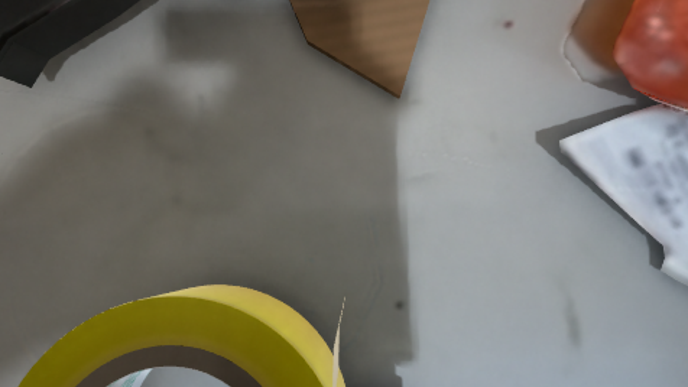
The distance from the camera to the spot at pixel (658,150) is 190 mm.
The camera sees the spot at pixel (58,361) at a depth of 131 mm.
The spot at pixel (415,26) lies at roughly 206 mm from the camera.
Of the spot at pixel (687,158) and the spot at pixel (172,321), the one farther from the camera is the spot at pixel (687,158).
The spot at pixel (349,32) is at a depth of 206 mm.
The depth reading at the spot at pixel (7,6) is 173 mm.
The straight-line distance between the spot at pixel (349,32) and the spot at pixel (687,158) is 183 mm.
